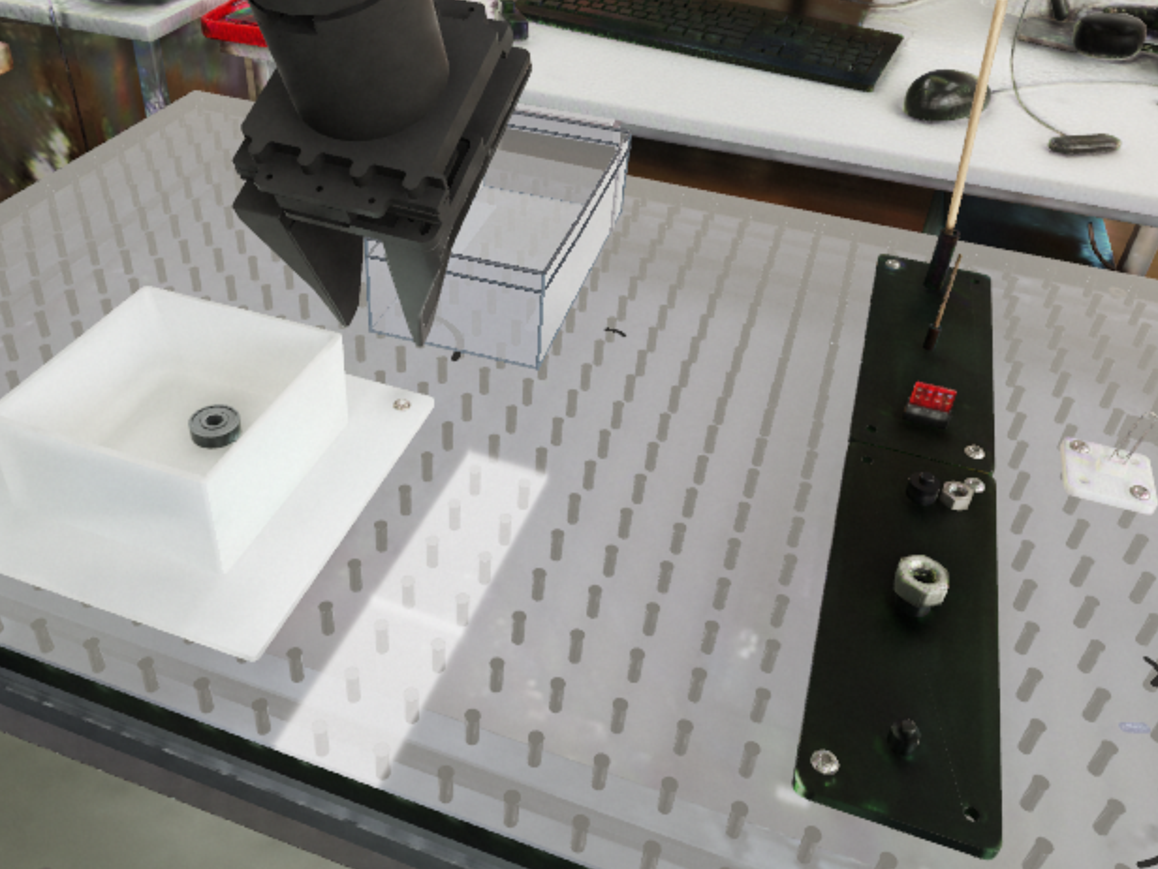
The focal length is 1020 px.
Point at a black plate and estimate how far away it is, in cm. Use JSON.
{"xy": [910, 738], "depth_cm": 36.6}
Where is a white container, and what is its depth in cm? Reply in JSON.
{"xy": [322, 441], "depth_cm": 48.2}
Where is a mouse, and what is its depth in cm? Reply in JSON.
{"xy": [931, 104], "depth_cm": 99.9}
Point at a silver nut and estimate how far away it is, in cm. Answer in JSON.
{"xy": [918, 595], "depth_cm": 40.9}
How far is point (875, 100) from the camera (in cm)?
104.8
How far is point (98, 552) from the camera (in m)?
0.430
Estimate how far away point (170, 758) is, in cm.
40.8
